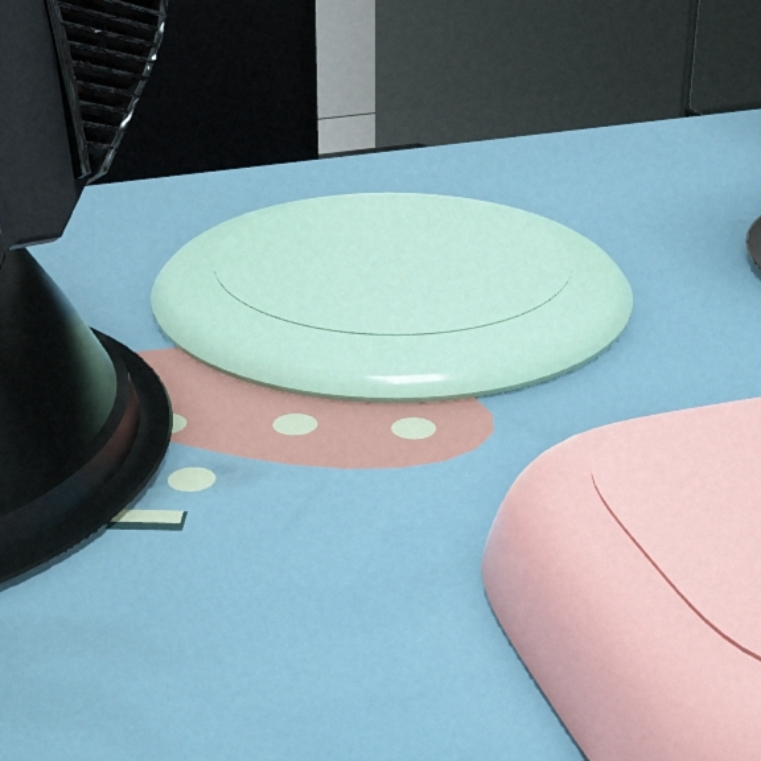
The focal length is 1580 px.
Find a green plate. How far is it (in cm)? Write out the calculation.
Location: (411, 309)
Edges: (150, 297), (632, 297)
Span in the image = 632 − 150 = 482 px
True span ≈ 13.4 cm
Distance = focal length × true span ÷ span in the image = 1580 × 13.4 ÷ 482 = 43.9 cm
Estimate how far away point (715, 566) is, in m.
0.28
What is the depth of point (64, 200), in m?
0.29
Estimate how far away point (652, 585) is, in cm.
28.2
